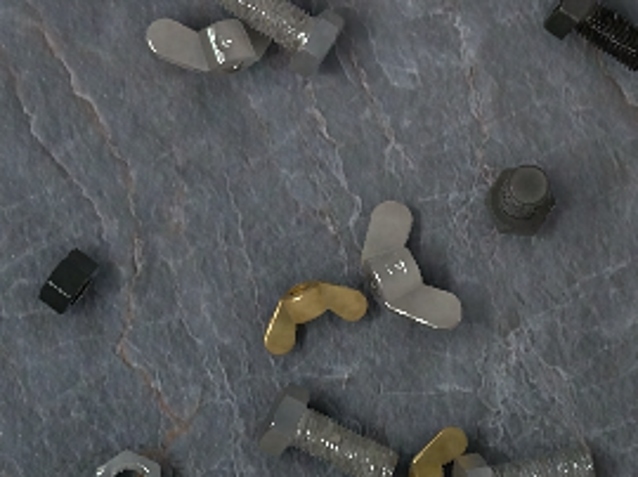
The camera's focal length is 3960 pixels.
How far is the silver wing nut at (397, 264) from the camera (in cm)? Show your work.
Actual span ~ 5.1 cm
Edge pixels: (371, 216), (433, 330)
Span in pixels = sqrt((433 - 371)**2 + (330 - 216)**2) = 130 px
Distance from the camera = focal length * actual span / span in pixels = 3960 * 5.1 / 130 = 155.4 cm
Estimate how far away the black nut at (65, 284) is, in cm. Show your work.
Actual span ~ 2.3 cm
Edge pixels: (49, 306), (87, 256)
Span in pixels = sqrt((87 - 49)**2 + (306 - 256)**2) = 63 px
Distance from the camera = focal length * actual span / span in pixels = 3960 * 2.3 / 63 = 144.6 cm
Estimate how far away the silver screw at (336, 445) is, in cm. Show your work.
Actual span ~ 5.1 cm
Edge pixels: (269, 412), (391, 473)
Span in pixels = sqrt((391 - 269)**2 + (473 - 412)**2) = 136 px
Distance from the camera = focal length * actual span / span in pixels = 3960 * 5.1 / 136 = 148.5 cm
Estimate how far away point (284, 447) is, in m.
1.445
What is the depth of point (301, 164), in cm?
148.9
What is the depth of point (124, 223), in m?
1.480
